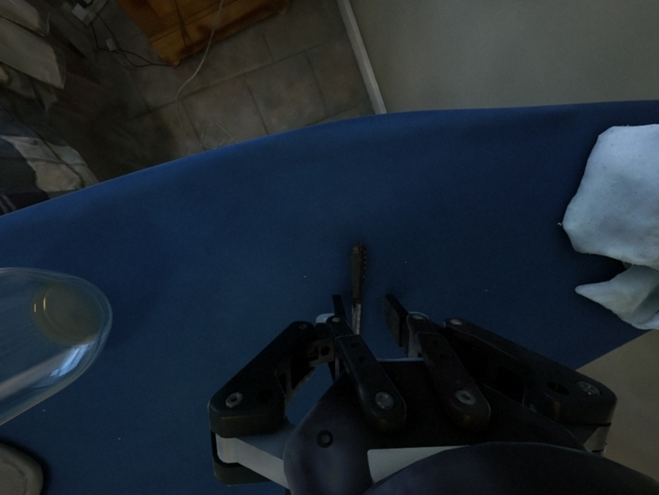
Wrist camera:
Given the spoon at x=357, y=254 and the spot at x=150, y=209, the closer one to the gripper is the spoon at x=357, y=254.
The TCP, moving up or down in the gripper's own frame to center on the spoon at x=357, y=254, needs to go 4 centimetres up.
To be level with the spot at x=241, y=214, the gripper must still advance 1 centimetre.
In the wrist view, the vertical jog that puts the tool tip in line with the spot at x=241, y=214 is 7 centimetres up.
